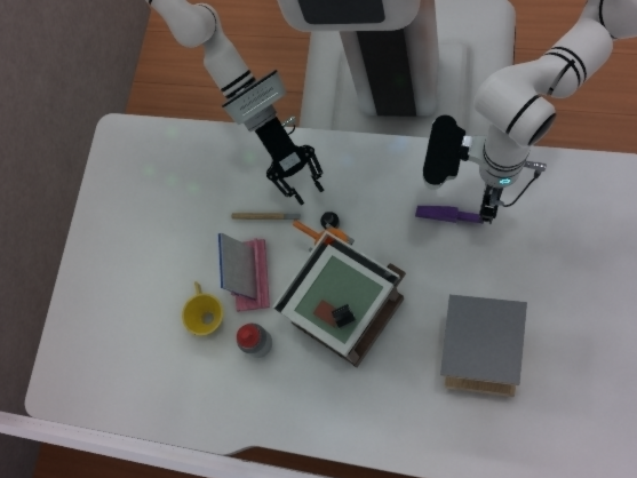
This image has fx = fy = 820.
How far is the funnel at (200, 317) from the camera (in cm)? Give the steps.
Physical size ≈ 7.2 cm
Endpoints: (194, 333), (210, 295)
Size in pixels = √((210 − 194)² + (333 − 295)²) = 41 px
Depth = focal length × physical size ÷ size in pixels = 820 × 7.2 ÷ 41 = 144.0 cm
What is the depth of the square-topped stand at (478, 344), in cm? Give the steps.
Physical size ≈ 11.0 cm
Endpoints: (443, 341), (522, 349)
Size in pixels = √((522 − 443)² + (349 − 341)²) = 79 px
Depth = focal length × physical size ÷ size in pixels = 820 × 11.0 ÷ 79 = 114.2 cm
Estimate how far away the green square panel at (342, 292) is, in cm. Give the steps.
Physical size ≈ 10.4 cm
Endpoints: (319, 328), (357, 271)
Size in pixels = √((357 − 319)² + (328 − 271)²) = 69 px
Depth = focal length × physical size ÷ size in pixels = 820 × 10.4 ÷ 69 = 123.6 cm
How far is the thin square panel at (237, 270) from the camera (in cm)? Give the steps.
Physical size ≈ 9.5 cm
Endpoints: (236, 240), (239, 294)
Size in pixels = √((239 − 236)² + (294 − 240)²) = 54 px
Depth = focal length × physical size ÷ size in pixels = 820 × 9.5 ÷ 54 = 144.3 cm
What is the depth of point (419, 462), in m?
1.284
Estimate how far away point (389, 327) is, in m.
1.354
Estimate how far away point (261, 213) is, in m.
1.455
